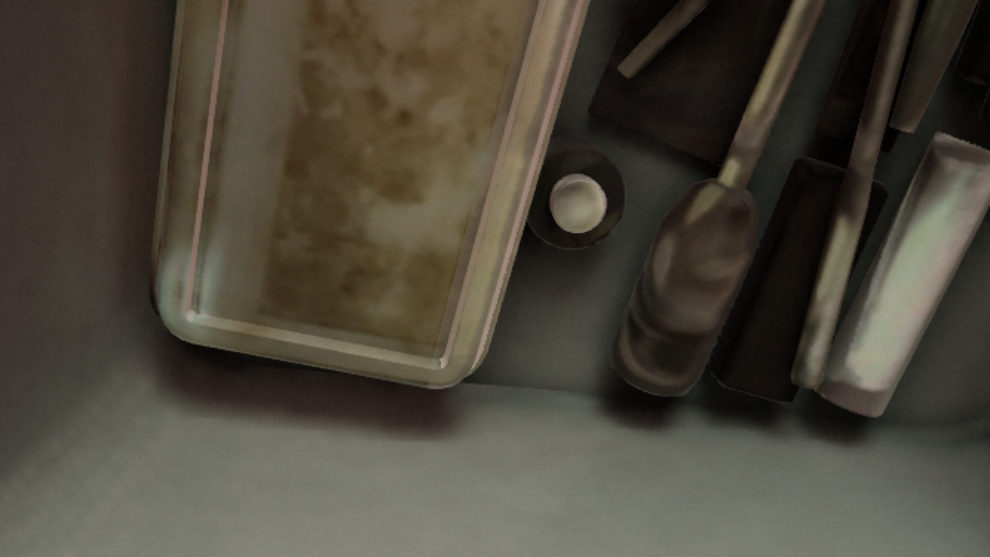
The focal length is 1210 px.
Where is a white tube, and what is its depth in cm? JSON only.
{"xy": [922, 242], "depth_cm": 22.6}
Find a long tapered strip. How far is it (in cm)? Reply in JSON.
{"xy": [938, 20], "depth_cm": 20.6}
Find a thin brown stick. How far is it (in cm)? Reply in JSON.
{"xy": [637, 58], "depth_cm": 21.8}
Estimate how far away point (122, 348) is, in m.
0.218
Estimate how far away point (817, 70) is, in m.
0.226
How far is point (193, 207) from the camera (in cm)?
19.7
